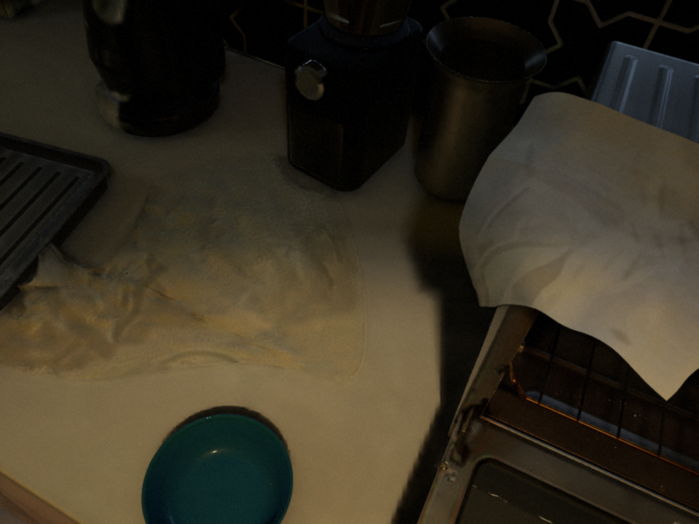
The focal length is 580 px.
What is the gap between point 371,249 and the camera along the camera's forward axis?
67.3 centimetres

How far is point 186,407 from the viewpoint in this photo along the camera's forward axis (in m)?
0.54

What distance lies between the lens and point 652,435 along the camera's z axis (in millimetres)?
472

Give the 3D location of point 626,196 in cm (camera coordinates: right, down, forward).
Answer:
(17.6, -4.1, 36.8)

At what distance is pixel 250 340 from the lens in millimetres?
582

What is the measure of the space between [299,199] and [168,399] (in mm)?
290

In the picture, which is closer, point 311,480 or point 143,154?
point 311,480

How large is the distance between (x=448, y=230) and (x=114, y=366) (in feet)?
1.31

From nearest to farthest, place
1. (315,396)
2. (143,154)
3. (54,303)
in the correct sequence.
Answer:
(315,396) → (54,303) → (143,154)

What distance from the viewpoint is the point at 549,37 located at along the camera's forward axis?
676 millimetres

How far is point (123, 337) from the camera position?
0.57m

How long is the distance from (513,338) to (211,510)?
0.29 m

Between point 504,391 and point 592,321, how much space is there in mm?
200

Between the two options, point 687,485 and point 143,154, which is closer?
point 687,485

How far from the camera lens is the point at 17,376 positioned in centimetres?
54.5

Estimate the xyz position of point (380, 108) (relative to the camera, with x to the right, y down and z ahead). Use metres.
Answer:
(0.036, -0.176, 0.665)

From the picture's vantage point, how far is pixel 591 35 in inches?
25.71
